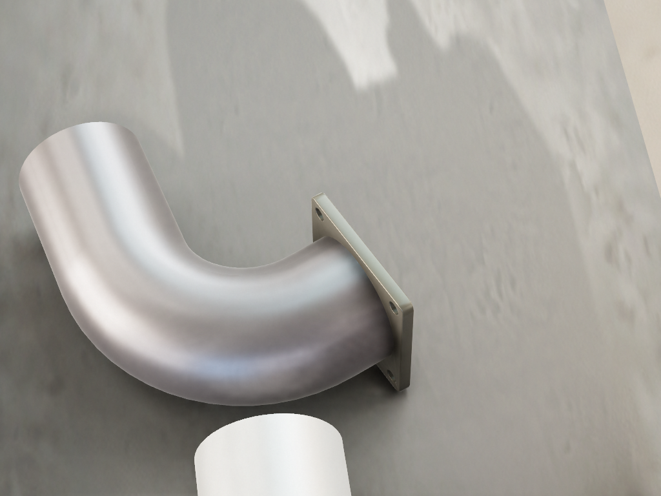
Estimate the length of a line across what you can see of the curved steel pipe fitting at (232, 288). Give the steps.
Real span ≈ 28.2 cm
Edges: (33, 222), (411, 348)
Apparent span = sqrt((411 - 33)^2 + (348 - 222)^2) = 398 px
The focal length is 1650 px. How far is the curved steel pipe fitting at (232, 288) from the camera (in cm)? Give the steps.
Depth = focal length * real span / apparent span = 1650 * 28.2 / 398 = 116.9 cm
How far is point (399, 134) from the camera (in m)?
1.307
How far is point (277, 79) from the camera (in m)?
1.340
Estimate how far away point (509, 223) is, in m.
1.257
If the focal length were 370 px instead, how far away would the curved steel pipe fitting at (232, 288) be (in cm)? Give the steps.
Depth = focal length * real span / apparent span = 370 * 28.2 / 398 = 26.2 cm
